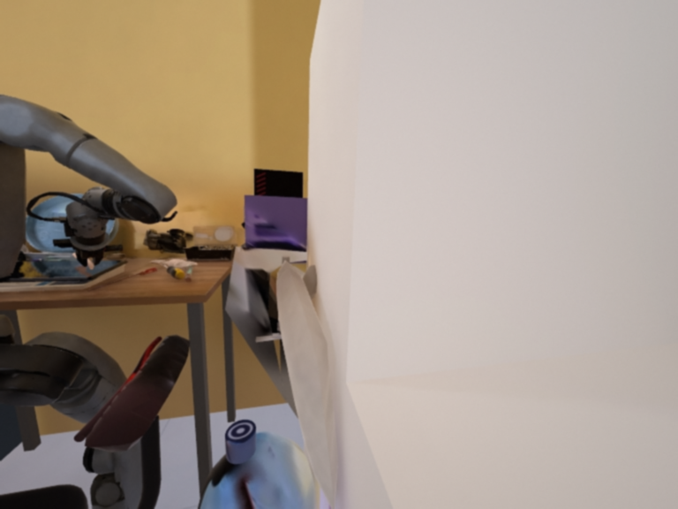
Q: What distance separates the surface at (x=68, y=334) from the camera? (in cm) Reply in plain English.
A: Somewhere near 46.4 centimeters.
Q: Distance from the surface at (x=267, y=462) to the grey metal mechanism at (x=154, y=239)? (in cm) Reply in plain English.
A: Approximately 82.8 centimeters.
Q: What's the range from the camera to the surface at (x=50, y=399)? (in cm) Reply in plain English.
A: Approximately 42.1 centimeters.
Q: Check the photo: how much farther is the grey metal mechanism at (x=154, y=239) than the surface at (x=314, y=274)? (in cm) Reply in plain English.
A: by 37.6 centimeters
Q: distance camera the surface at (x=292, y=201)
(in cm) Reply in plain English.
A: I'd say 71.2 centimeters.
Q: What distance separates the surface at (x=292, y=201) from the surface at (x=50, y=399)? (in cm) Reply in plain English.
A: Around 60.7 centimeters, point to point.
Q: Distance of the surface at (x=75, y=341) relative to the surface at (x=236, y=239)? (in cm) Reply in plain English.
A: About 60.3 centimeters, straight-line.
